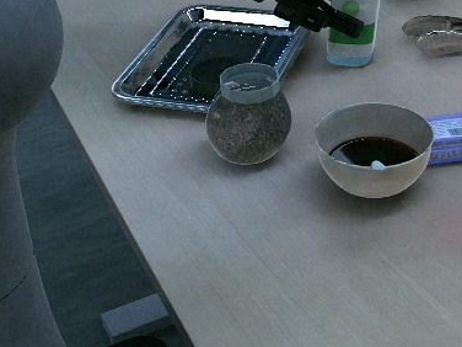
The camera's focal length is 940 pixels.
Input: How far should the jaws open to grab the glass jar at (253, 89), in centimetres? A rough figure will do. Reply in plain English.
Output: 9 cm wide.
Input: How far does the glass jar at (253, 89) lie from the point of view of this shot, in centimetres? A rough figure will do. Reply in plain English.
Output: Maybe 96 cm.
